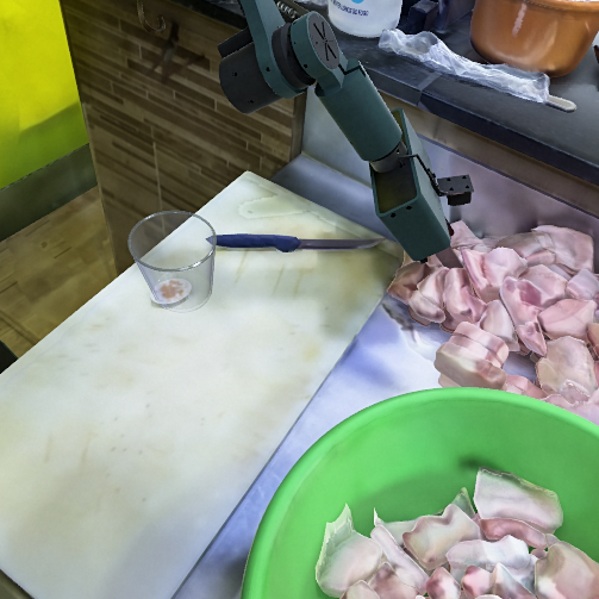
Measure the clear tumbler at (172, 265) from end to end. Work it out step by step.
Actual span ≈ 10.5 cm
Edges: (172, 211), (172, 310)
Span in pixels = 310 − 211 = 99 px
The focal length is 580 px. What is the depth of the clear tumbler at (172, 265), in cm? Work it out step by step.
Distance = focal length × actual span / span in pixels = 580 × 10.5 / 99 = 61.5 cm
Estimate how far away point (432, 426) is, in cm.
44.4
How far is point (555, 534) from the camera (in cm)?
46.8
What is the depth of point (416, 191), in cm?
52.2
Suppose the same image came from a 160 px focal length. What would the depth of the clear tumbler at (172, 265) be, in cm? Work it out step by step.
Distance = focal length × actual span / span in pixels = 160 × 10.5 / 99 = 17.0 cm
